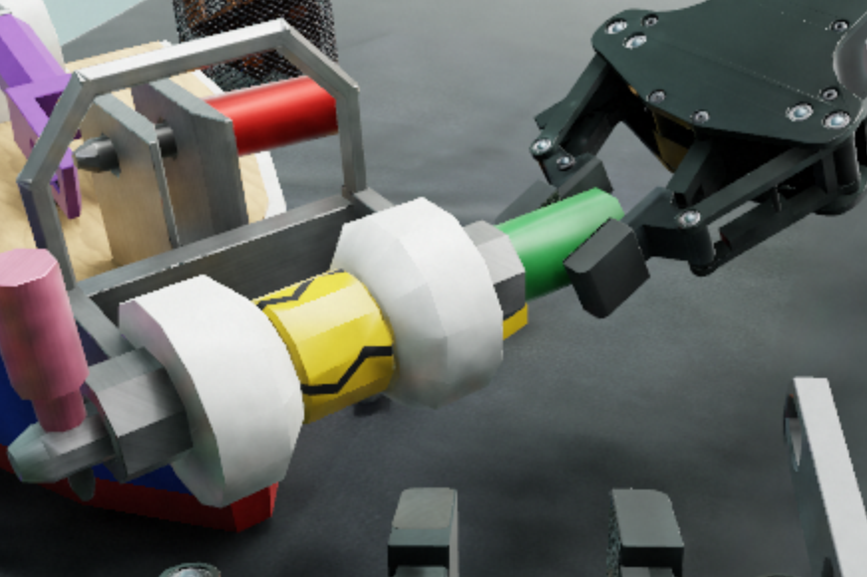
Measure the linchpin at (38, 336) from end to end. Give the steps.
Real span ≈ 3.7 cm
Edges: (9, 250), (69, 429)
Span in the image = √((69 − 9)² + (429 − 250)²) = 189 px
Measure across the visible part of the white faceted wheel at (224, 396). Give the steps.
Real span ≈ 4.7 cm
Edges: (181, 282), (260, 489)
Span in the image = √((260 − 181)² + (489 − 282)²) = 222 px
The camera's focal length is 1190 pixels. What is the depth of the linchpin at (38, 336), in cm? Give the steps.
Distance from the camera = focal length × real span / span in the image = 1190 × 3.7 / 189 = 23.3 cm
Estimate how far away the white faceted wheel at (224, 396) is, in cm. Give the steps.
Distance from the camera = focal length × real span / span in the image = 1190 × 4.7 / 222 = 25.2 cm
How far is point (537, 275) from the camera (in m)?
0.296
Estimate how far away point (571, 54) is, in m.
0.696
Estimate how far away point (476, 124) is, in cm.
62.0
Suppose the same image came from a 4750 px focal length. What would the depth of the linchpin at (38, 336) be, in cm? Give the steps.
Distance from the camera = focal length × real span / span in the image = 4750 × 3.7 / 189 = 93.0 cm
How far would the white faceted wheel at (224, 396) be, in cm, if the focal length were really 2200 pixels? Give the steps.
Distance from the camera = focal length × real span / span in the image = 2200 × 4.7 / 222 = 46.6 cm
